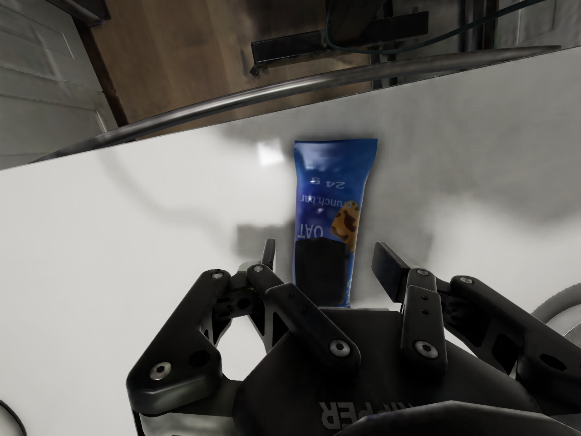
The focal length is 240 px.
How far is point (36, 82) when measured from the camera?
610 millimetres

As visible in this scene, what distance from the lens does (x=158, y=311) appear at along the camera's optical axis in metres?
0.198

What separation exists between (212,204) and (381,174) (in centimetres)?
12.1

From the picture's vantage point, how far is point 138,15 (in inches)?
34.69

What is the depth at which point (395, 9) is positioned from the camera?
0.887m

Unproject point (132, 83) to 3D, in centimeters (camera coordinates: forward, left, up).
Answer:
(94.9, 62.7, 53.2)

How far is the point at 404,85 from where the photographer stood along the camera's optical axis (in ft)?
0.491

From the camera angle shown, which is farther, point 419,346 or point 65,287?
point 65,287

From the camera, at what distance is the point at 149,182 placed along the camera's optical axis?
0.165 m

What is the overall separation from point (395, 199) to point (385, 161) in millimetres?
29

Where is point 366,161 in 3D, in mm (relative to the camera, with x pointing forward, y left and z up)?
(151, -48, 36)

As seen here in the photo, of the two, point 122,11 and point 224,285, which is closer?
point 224,285

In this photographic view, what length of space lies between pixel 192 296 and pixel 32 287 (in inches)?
7.50

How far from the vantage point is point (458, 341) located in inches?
8.44

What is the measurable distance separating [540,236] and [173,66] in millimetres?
1162

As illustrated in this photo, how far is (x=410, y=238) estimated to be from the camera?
0.597 feet

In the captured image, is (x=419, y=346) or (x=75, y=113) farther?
(x=75, y=113)
